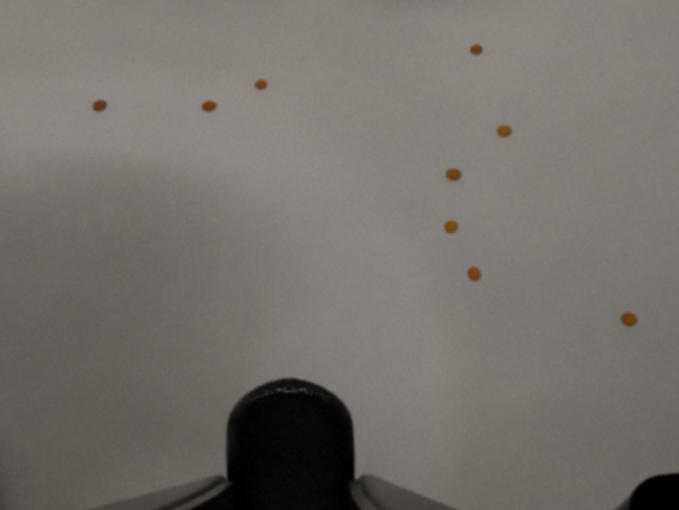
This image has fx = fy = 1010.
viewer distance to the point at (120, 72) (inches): 12.4
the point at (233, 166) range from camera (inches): 11.6
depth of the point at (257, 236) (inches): 11.0
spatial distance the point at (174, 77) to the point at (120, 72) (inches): 0.7
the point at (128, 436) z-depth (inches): 9.8
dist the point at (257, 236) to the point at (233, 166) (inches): 1.0
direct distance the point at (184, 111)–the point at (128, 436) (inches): 4.1
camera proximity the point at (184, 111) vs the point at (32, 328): point at (32, 328)
